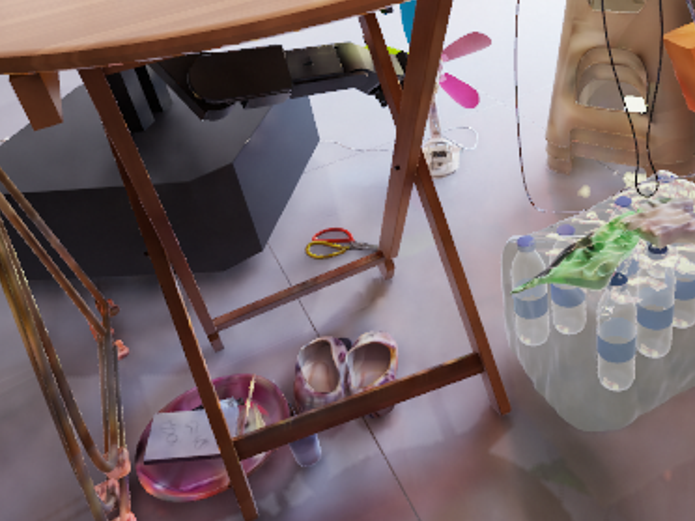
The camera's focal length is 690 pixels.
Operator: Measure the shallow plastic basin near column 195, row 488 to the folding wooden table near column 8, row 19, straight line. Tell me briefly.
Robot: Somewhere around 0.70 meters.
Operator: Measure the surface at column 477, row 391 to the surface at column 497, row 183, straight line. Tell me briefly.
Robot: Somewhere around 0.61 meters.
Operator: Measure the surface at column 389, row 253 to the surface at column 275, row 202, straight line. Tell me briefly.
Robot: Somewhere around 0.38 meters.
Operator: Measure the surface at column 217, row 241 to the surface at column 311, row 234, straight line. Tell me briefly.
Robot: Somewhere around 0.23 meters.
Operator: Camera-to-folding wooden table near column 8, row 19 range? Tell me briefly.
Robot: Maybe 0.58 meters.
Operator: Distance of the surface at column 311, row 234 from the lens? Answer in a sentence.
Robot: I'd estimate 1.52 meters.
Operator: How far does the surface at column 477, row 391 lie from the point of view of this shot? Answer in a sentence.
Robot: The depth is 1.07 meters.
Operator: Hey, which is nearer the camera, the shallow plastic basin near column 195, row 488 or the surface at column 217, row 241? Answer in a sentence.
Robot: That would be the shallow plastic basin near column 195, row 488.
